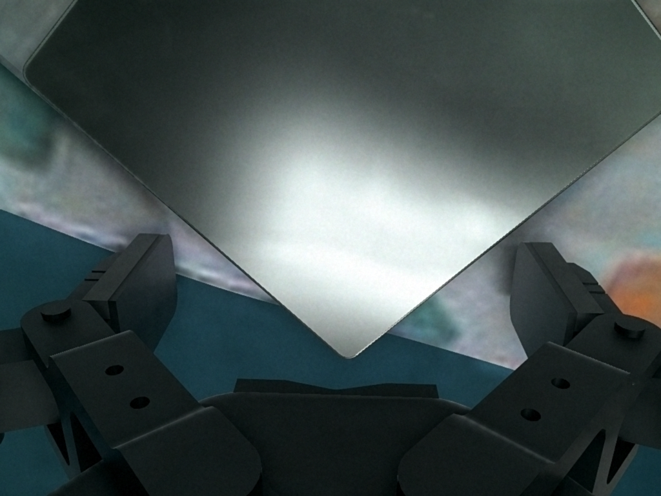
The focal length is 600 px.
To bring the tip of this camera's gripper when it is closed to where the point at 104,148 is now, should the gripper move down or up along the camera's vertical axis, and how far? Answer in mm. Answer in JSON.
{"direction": "up", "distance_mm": 25}

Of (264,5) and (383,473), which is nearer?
(383,473)

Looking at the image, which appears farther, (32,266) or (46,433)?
(32,266)

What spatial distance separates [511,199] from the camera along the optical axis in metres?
0.131

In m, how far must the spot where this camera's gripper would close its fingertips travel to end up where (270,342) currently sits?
0.032

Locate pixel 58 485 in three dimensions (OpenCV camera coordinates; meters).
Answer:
(-0.087, 0.076, 0.192)

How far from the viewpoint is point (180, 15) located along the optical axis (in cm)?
11.9

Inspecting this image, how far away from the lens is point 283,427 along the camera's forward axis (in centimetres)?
8.3

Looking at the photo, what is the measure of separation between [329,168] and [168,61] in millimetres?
39

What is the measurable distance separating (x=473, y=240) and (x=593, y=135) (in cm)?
3.3

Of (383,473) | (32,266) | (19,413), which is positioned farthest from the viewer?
(32,266)

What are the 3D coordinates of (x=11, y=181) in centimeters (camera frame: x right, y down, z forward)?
(-8.0, -1.7, 15.1)

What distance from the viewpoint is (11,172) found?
15.0cm

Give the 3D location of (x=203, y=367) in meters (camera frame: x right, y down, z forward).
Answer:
(-0.036, 0.034, 0.172)

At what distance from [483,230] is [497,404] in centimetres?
6.2

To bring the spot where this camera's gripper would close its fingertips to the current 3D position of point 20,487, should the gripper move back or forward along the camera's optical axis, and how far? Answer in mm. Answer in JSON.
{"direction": "forward", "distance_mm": 36}

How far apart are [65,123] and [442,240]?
3.68 inches

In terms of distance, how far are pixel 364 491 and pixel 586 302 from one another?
0.214 feet

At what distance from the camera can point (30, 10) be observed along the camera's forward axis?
0.125 metres

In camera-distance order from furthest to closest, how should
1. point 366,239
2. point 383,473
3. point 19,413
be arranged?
point 366,239 → point 19,413 → point 383,473

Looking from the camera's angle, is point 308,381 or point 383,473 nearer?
point 383,473

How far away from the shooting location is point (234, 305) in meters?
0.164

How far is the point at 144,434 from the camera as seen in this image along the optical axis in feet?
0.234

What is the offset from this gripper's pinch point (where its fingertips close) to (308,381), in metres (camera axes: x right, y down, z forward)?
(-0.009, 0.034, 0.015)

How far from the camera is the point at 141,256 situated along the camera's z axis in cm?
13.4

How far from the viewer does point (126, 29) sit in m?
0.120

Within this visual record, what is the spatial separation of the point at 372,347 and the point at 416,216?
0.161 feet
